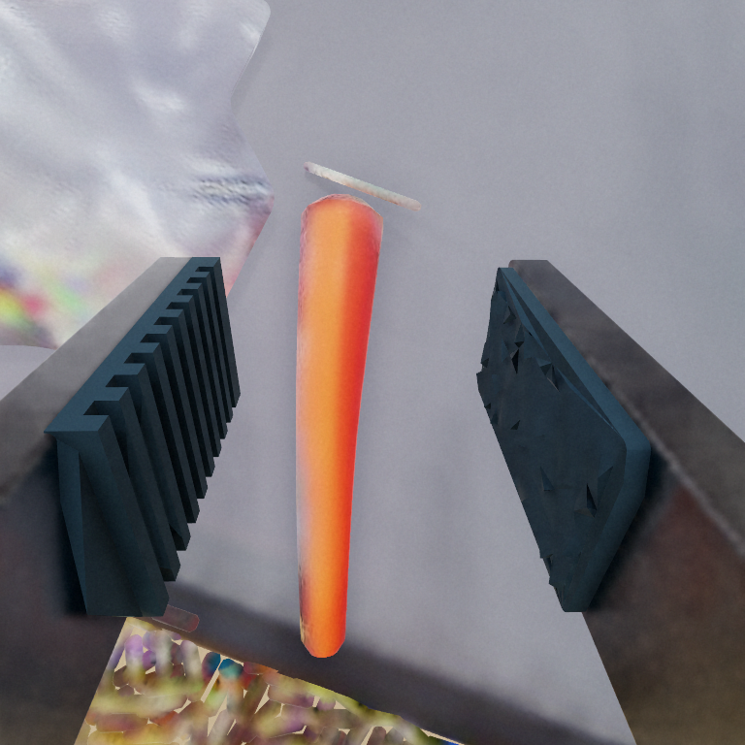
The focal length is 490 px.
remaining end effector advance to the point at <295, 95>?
Around 8.3 centimeters
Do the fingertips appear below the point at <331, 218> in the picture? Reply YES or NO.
YES
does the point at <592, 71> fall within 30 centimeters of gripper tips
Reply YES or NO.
YES
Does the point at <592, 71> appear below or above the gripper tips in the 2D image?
Above
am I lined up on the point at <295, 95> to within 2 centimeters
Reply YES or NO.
NO
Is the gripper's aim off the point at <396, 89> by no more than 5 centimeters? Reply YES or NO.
YES
